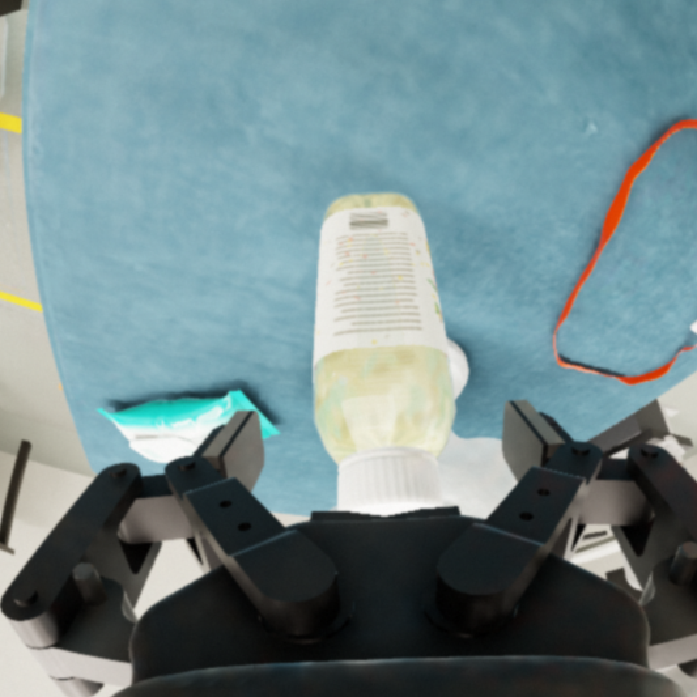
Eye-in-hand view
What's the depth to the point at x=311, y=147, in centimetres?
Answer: 21.5 cm
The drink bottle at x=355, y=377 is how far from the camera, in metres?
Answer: 0.162 m
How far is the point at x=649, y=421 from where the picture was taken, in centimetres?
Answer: 59.8 cm
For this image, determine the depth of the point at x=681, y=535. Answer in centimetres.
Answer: 6.0 cm
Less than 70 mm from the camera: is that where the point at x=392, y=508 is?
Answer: nope
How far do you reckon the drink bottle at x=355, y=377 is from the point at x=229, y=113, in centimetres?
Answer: 15.4 cm
